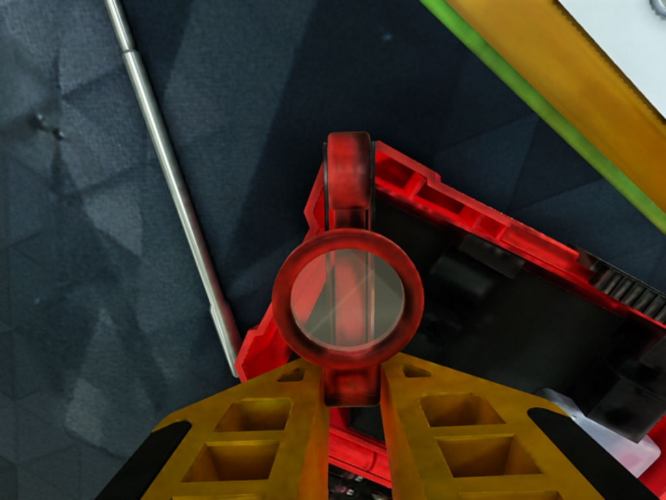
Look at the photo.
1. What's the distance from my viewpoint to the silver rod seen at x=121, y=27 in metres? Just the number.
0.111
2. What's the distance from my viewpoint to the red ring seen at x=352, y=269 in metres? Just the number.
0.073
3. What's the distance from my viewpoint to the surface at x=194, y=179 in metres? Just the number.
0.126
